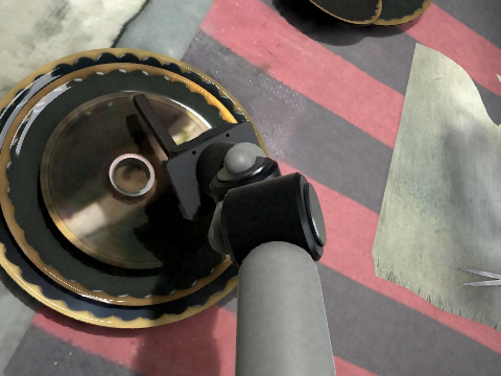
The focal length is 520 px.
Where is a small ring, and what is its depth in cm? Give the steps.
Location: (148, 167)
Edge pixels: (113, 193), (147, 160)
Span in pixels = √((147 − 113)² + (193 − 160)²) = 47 px
Physical span ≈ 5.4 cm
Distance from the camera = focal length × physical span ÷ span in pixels = 520 × 5.4 ÷ 47 = 59.7 cm
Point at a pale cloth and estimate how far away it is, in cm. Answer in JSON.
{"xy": [494, 218], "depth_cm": 86.9}
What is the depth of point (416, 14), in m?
0.888
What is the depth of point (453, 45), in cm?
95.7
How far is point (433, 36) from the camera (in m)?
0.942
